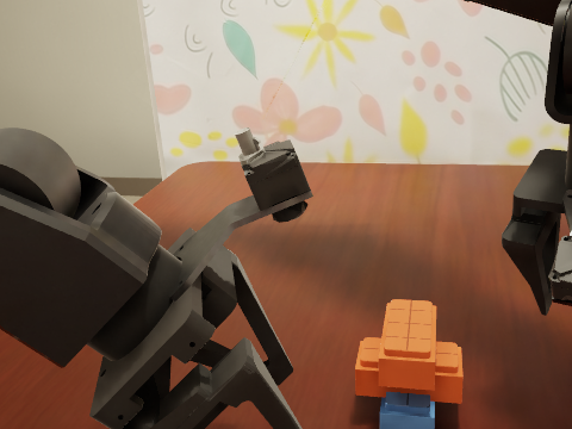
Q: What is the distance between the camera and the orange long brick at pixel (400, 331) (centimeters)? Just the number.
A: 37.9
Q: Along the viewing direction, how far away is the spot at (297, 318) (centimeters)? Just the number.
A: 52.1
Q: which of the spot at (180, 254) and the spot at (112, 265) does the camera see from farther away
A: spot at (180, 254)
